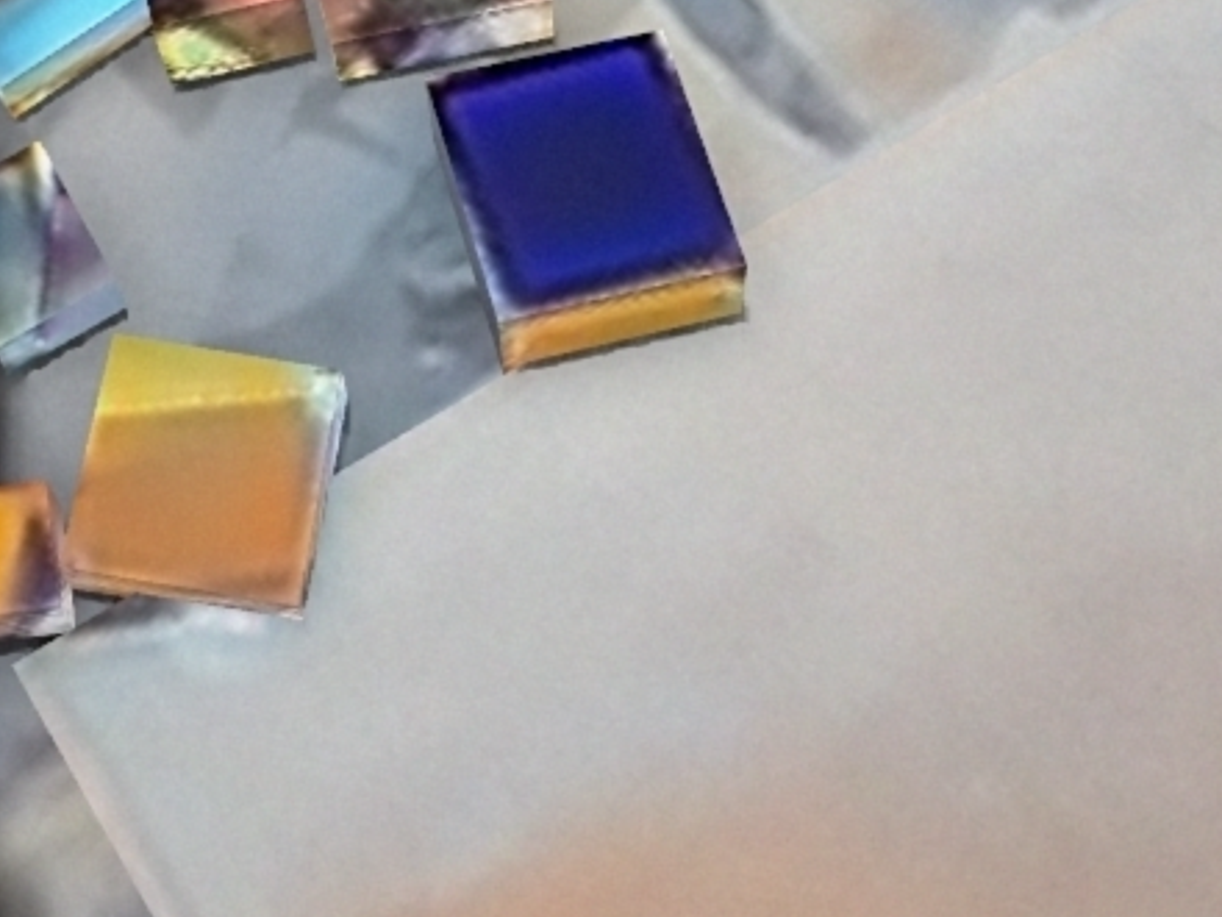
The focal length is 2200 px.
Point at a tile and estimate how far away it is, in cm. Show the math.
Pixel: (592, 257)
Opposite edges: (551, 53), (625, 338)
Span in pixels = sqrt((625 - 551)**2 + (338 - 53)**2) = 294 px
True span ~ 2.4 cm
Depth = focal length * true span / span in pixels = 2200 * 2.4 / 294 = 18.0 cm
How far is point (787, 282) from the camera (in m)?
0.18
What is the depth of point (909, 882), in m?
0.15
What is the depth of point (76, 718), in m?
0.16
